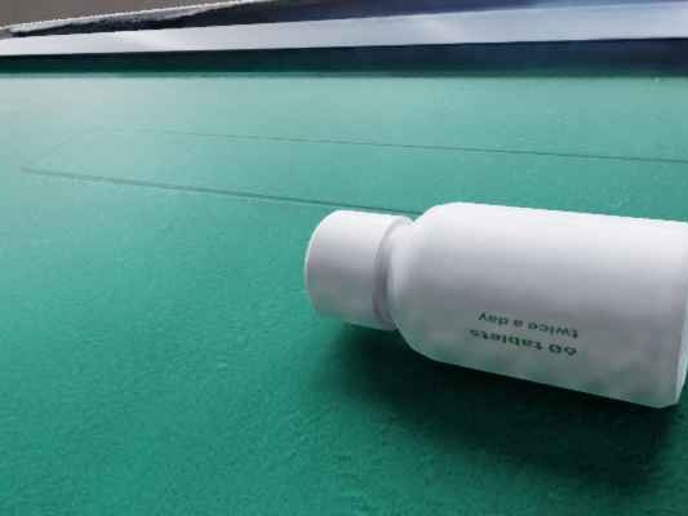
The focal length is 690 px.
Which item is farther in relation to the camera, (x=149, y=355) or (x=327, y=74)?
(x=327, y=74)

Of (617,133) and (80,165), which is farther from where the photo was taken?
(80,165)

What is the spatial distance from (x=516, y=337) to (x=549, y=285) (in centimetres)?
1.3

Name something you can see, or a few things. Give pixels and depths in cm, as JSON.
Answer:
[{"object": "white pill bottle", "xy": [457, 272], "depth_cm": 15.1}]

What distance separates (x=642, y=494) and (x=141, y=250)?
186 millimetres

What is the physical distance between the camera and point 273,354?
0.192 metres

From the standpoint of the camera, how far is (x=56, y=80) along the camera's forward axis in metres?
0.480

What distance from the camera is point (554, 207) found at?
22.8 cm

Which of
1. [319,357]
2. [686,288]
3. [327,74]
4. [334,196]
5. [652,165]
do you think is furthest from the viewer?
[327,74]

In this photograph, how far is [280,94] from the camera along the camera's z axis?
1.212 feet

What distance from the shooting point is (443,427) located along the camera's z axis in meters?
0.159

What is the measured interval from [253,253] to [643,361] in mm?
140

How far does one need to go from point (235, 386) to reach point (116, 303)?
0.220 ft

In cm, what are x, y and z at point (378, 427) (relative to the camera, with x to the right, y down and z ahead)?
(0.8, 4.0, 16.3)

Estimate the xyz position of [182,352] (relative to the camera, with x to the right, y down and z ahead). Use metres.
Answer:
(-0.047, 0.028, 0.200)

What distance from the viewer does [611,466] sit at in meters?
0.143

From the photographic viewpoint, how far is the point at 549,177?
245mm

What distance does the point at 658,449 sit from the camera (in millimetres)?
144
